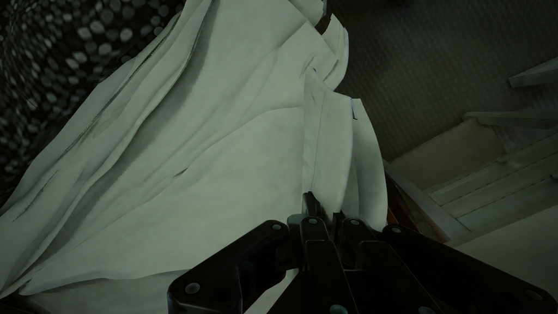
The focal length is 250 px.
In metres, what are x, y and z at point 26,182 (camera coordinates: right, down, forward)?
(-0.410, 0.042, 0.413)

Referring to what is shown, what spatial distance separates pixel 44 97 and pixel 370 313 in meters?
0.443

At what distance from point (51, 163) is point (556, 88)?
138.6 centimetres

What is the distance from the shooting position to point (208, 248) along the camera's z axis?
23.0cm

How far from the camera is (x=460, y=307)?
103 millimetres

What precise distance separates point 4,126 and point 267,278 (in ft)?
1.449

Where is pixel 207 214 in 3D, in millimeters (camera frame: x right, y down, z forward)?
(-69, 56, 245)

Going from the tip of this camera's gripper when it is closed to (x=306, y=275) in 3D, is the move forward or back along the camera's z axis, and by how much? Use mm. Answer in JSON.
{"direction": "back", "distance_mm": 78}

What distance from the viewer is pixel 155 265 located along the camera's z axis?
0.278 metres

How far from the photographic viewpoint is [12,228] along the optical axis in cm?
43.1

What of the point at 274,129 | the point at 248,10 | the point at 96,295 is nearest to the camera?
the point at 274,129

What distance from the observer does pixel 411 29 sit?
899 mm

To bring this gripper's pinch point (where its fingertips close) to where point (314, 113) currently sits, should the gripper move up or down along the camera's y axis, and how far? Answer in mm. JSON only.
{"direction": "up", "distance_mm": 61}

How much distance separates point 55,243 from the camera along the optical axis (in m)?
0.432

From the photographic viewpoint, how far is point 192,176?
0.962 ft

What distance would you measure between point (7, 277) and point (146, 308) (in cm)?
24.5

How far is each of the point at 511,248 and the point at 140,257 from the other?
1.522ft

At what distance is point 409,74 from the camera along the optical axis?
926 mm

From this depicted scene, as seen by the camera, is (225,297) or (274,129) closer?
(225,297)

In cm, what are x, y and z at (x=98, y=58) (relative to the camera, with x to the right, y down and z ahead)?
(-23.4, -12.8, 32.8)

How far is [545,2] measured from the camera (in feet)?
2.670

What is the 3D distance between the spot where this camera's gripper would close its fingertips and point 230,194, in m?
0.101

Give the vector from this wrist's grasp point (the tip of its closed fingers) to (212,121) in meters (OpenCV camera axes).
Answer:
(-0.110, -0.078, 0.149)

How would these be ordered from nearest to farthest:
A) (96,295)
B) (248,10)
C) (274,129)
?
1. (274,129)
2. (248,10)
3. (96,295)

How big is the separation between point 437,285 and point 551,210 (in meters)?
0.346

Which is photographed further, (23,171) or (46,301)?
(46,301)

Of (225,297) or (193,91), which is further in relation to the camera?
(193,91)
